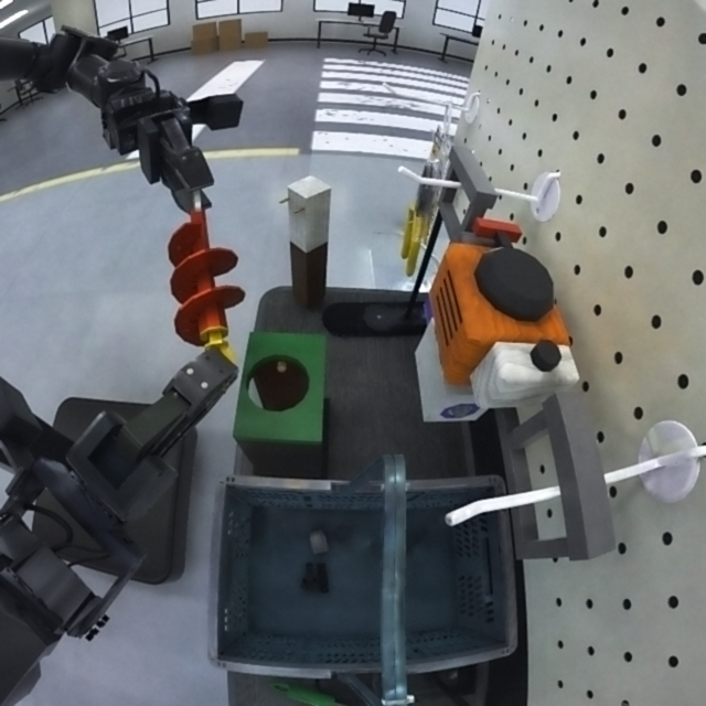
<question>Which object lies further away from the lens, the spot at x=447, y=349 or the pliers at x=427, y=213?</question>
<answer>the pliers at x=427, y=213</answer>
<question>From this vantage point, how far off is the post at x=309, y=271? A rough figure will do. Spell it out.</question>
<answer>fifty-five centimetres</answer>
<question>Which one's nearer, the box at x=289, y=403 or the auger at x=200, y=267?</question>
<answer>the auger</answer>
